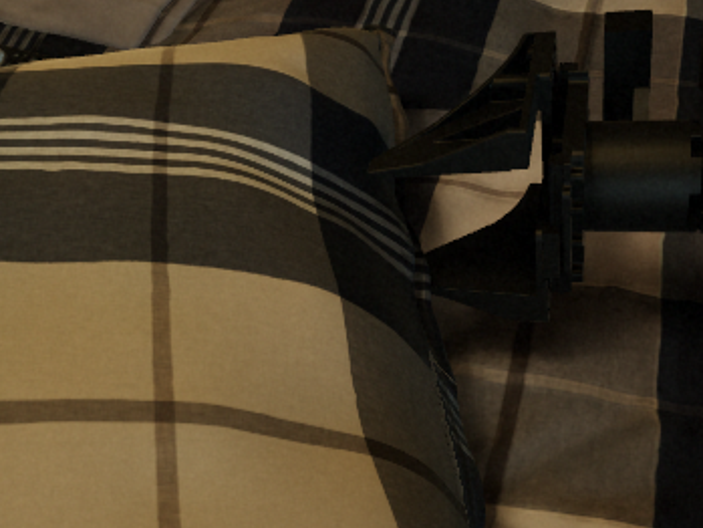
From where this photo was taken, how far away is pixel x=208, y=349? Approximately 12.8 in
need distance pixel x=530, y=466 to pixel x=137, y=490 Approximately 10.5 in
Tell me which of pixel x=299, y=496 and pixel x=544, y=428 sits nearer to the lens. Pixel x=299, y=496
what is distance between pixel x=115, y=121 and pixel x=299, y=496 Approximately 8.1 in
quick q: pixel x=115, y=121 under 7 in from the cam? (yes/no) No
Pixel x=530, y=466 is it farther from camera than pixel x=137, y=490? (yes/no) Yes
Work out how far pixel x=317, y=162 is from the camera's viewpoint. Approximately 18.0 in
